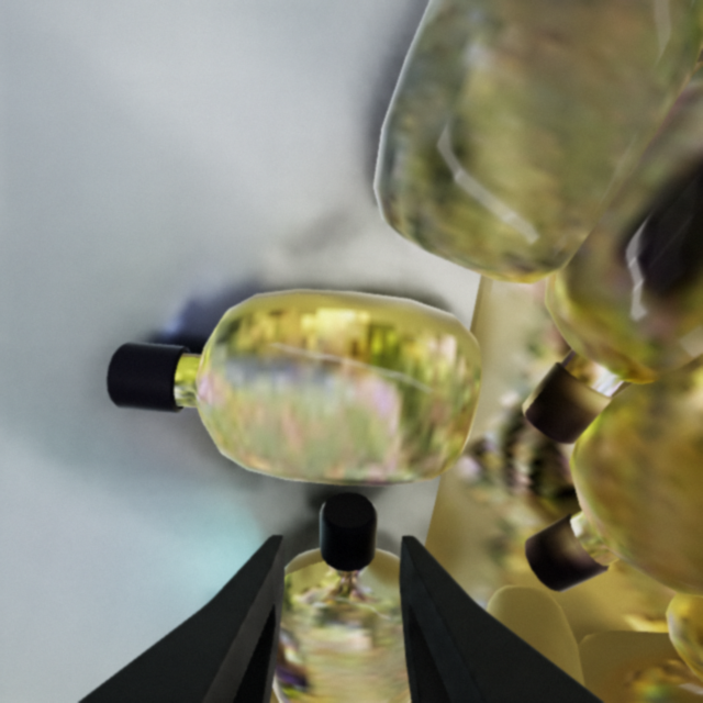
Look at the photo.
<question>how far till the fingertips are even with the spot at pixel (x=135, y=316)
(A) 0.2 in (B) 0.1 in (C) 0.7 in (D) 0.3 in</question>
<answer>(C)</answer>
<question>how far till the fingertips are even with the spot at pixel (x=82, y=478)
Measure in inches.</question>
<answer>0.8 in</answer>
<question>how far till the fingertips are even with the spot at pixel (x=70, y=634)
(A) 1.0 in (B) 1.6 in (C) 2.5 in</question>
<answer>(A)</answer>
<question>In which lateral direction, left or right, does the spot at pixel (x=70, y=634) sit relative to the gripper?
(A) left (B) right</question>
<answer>(A)</answer>
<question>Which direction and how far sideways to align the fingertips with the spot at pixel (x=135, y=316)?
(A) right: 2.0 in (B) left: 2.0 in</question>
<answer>(B)</answer>
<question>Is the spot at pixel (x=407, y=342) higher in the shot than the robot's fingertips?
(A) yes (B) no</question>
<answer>(A)</answer>
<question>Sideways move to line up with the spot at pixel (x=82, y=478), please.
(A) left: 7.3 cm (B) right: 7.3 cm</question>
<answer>(A)</answer>
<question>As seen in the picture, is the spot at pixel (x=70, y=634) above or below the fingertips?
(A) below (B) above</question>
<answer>(A)</answer>
